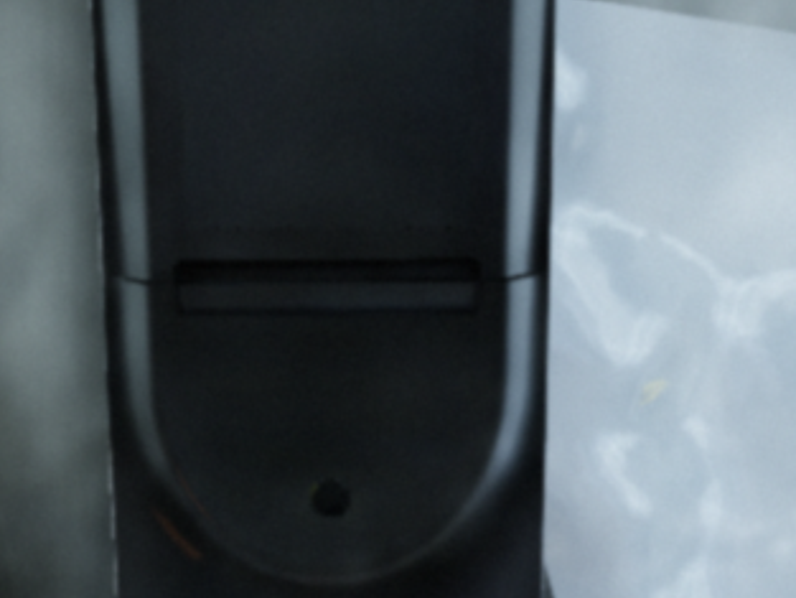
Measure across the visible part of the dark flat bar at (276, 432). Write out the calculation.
Actual size ≈ 4.8 cm
Opposite edges: (109, 432), (546, 432)
Size in pixels = 546 - 109 = 437 px
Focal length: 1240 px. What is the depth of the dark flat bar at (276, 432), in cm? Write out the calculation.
Distance = focal length × actual size / size in pixels = 1240 × 4.8 / 437 = 13.6 cm
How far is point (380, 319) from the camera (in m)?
0.124
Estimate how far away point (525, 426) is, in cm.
13.6
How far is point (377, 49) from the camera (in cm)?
11.9
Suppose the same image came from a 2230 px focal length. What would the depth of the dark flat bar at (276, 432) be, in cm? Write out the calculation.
Distance = focal length × actual size / size in pixels = 2230 × 4.8 / 437 = 24.5 cm
